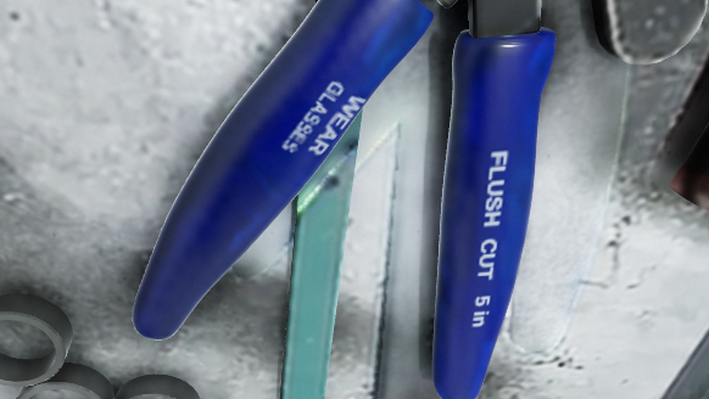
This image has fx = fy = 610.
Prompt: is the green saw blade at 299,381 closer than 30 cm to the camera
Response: yes

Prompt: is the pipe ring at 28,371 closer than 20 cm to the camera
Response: yes

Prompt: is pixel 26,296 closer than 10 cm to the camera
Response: no

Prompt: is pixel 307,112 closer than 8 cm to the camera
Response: no

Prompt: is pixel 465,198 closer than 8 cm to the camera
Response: no

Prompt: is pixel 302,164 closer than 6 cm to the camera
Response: no

